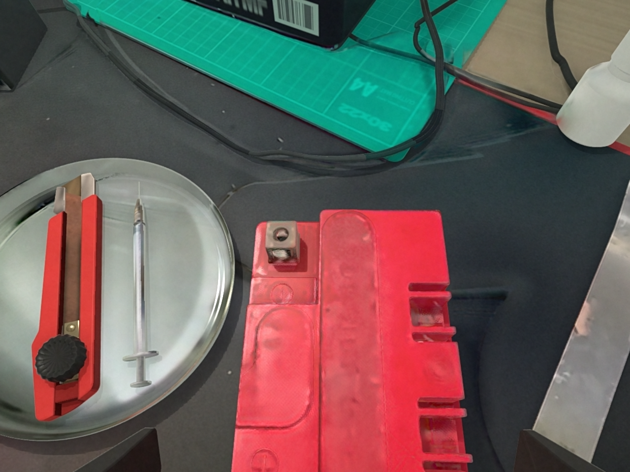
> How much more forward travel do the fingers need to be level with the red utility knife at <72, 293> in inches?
Roughly 4.5 in
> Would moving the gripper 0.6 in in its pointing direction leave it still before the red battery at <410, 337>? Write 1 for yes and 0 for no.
1
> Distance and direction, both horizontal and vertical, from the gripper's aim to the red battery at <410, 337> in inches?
0.9 in to the right; 0.6 in up
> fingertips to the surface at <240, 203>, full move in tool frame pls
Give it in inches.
2.1 in to the left; 1.1 in up; 6.3 in forward
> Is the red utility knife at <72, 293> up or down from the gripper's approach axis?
Down
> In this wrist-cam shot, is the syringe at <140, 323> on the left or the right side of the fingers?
Left
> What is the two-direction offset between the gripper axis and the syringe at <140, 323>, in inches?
3.8 in to the left; 0.8 in down
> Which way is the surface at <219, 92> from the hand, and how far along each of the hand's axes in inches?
3.1 in to the left; 3.7 in up; 8.7 in forward
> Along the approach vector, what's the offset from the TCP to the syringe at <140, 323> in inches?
Roughly 4.0 in
